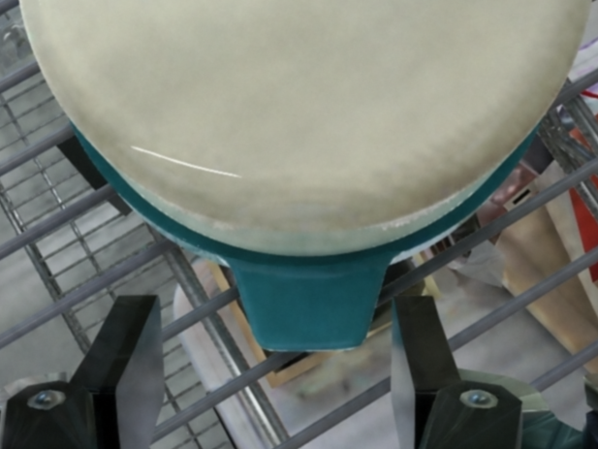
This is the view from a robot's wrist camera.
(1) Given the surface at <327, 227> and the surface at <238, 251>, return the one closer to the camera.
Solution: surface at <327, 227>
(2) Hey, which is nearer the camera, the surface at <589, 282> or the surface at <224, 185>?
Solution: surface at <224, 185>
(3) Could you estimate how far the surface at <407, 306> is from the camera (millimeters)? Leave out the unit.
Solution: 146
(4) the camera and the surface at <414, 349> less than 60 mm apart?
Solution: no
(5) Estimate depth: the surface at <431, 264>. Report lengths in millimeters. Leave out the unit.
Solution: 213
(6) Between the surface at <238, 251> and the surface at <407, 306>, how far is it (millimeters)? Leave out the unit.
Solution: 59
